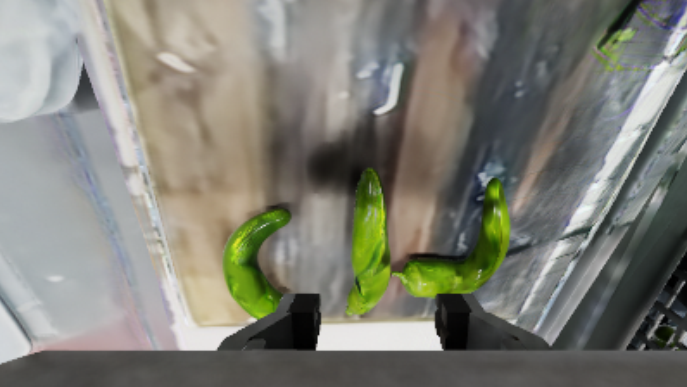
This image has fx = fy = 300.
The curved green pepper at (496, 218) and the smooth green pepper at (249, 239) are 0.220 meters apart.
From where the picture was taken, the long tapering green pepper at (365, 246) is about 0.260 meters away.
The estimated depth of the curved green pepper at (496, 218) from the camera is 0.272 meters.
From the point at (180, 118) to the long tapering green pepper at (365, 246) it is 0.173 meters.
